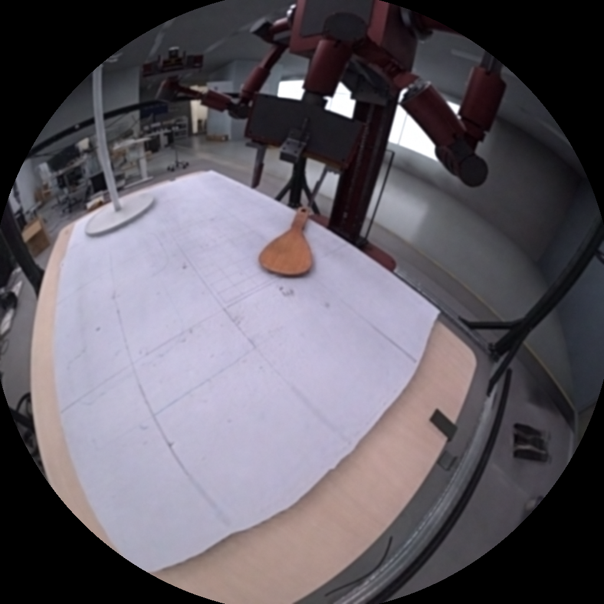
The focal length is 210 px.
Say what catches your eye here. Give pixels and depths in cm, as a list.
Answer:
- brown wooden spatula (278,260): 29.6 cm
- white hook stand (130,212): 36.0 cm

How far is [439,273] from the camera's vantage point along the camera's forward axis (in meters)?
1.57

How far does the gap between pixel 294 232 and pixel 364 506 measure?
0.39 metres

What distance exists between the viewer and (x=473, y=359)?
0.833 feet

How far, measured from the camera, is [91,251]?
0.28 meters

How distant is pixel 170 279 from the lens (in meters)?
0.26

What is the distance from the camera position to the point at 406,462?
160 mm

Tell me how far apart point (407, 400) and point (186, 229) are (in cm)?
43.6

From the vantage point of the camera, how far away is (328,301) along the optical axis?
0.874 feet

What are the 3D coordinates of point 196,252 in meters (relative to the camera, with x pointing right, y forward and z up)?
(-0.164, 0.299, 0.077)

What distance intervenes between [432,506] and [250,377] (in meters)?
1.02

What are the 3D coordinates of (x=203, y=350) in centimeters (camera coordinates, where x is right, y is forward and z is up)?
(-10.0, 20.0, -4.9)

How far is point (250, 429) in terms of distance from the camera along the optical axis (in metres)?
0.16

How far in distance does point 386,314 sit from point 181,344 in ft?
0.81

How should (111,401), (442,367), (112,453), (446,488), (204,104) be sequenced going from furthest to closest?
(446,488) > (204,104) > (442,367) > (111,401) > (112,453)

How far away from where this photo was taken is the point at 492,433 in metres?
0.67

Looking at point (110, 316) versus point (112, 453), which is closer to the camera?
point (112, 453)

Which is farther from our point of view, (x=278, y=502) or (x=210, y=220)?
(x=210, y=220)
